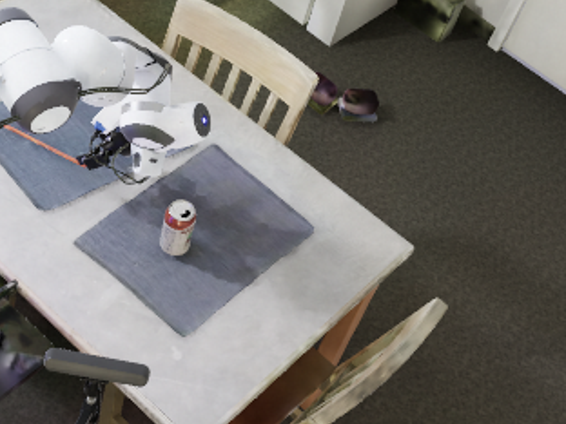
Work out whether the spot at (421,73) or the placemat @ (204,278) is the more distant one.

Ranking the spot at (421,73) and the placemat @ (204,278) by depth, the farther comes out as the spot at (421,73).

Out of the chair @ (251,423) and the spot at (563,202), which one is the farther away?

Of the two, the chair @ (251,423) and the spot at (563,202), the farther is the spot at (563,202).

How much is the distance from the placemat @ (204,278) to the chair @ (251,423)? Give it in meters.

As the crow flies, the placemat @ (204,278) to the chair @ (251,423) is 0.38 m.

depth of the spot at (173,365)
Give it in meters.

The spot at (173,365) sits 2.00 m from the camera.

Report the depth value at the spot at (387,285). Give it in meters.

The camera sees the spot at (387,285) at a depth of 3.22 m.

